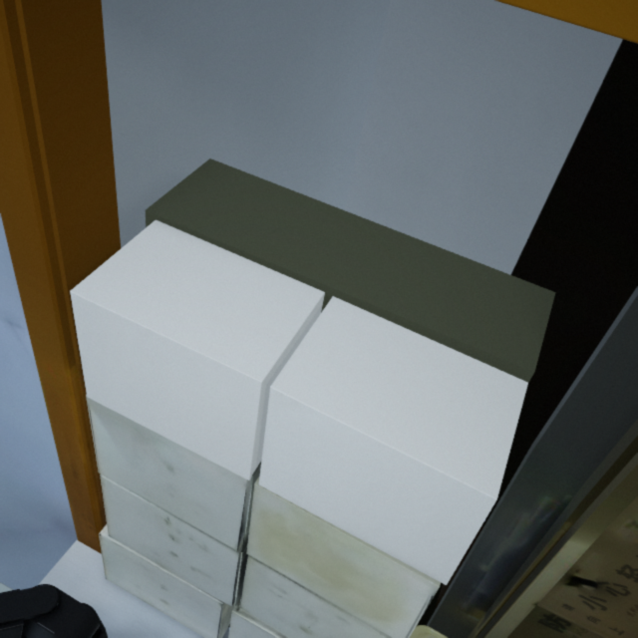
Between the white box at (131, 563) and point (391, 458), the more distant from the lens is the white box at (131, 563).
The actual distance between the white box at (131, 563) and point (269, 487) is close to 54.6 cm.
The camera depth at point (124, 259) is 88.1 cm.
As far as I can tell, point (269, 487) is 89.5 cm from the camera.
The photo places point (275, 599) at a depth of 109.9 cm.
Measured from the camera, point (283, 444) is 81.6 cm away.
